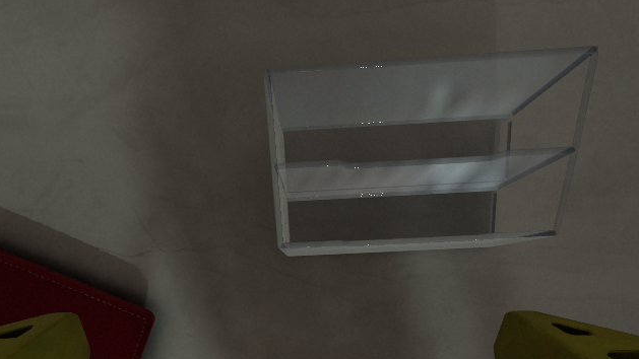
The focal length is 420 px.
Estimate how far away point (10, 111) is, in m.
0.202
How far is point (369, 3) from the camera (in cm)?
18.5
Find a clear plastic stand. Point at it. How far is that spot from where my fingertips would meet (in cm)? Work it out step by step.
Where the fingertips would meet: at (290, 330), depth ~ 9.6 cm
Clear plastic stand: at (360, 185), depth ~ 17.4 cm
Forward = object depth - fingertip depth = 17.4 - 9.6 = 7.8 cm
Right of the fingertips ~ 2.9 cm
Down from the fingertips ~ -4.3 cm
Total distance = sqrt(forward**2 + right**2 + down**2) = sqrt(7.8**2 + 2.9**2 + (-4.3)**2) = 9.4 cm
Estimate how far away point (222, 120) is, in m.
0.200
